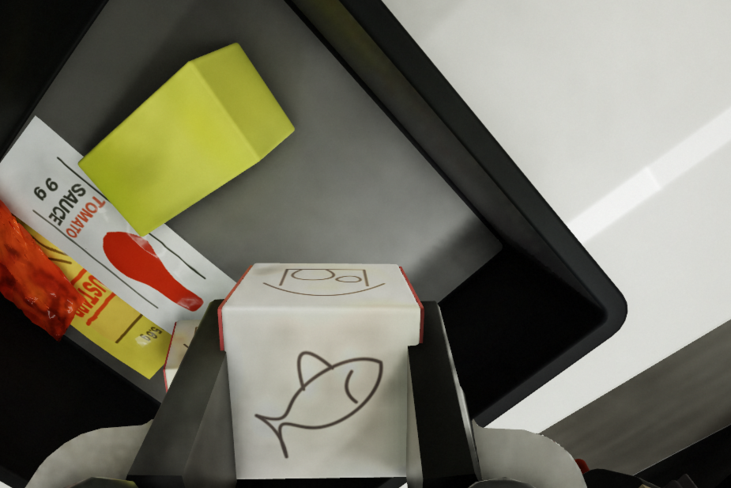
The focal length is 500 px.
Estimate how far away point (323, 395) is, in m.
0.075
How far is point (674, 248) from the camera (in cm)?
18.0
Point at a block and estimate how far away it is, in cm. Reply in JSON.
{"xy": [288, 319], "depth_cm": 7.2}
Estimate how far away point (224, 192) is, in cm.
16.7
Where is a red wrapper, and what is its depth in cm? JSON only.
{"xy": [53, 295], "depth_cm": 17.4}
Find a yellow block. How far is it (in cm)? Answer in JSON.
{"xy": [231, 100], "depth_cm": 13.5}
